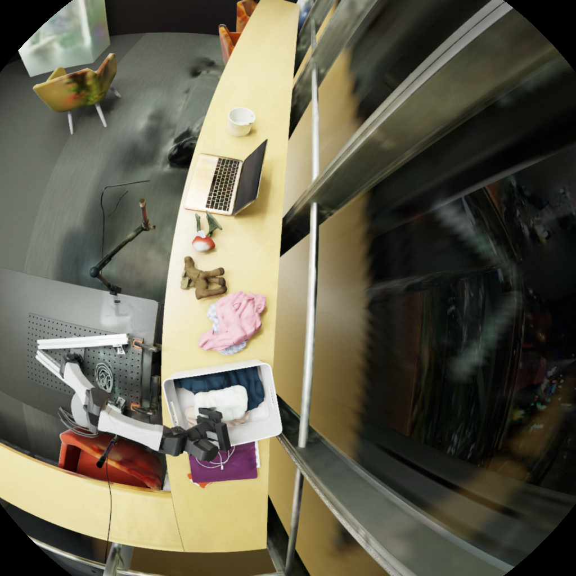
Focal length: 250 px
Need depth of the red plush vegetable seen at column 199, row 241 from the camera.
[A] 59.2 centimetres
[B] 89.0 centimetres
[B] 89.0 centimetres
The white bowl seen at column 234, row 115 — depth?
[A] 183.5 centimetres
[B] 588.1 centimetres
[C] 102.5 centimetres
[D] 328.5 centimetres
[C] 102.5 centimetres
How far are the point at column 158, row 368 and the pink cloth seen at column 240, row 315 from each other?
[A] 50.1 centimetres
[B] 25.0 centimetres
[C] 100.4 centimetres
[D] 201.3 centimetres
[C] 100.4 centimetres
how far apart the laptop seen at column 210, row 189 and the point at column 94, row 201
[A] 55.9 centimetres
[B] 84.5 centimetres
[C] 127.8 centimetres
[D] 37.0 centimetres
[C] 127.8 centimetres
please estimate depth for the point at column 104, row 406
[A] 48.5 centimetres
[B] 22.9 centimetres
[A] 48.5 centimetres
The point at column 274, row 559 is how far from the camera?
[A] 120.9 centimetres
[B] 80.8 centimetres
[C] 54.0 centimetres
[B] 80.8 centimetres
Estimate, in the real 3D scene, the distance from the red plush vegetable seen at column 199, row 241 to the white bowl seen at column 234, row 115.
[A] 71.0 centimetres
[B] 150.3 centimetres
[A] 71.0 centimetres
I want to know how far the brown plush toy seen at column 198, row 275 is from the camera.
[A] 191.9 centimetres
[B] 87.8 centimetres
[B] 87.8 centimetres
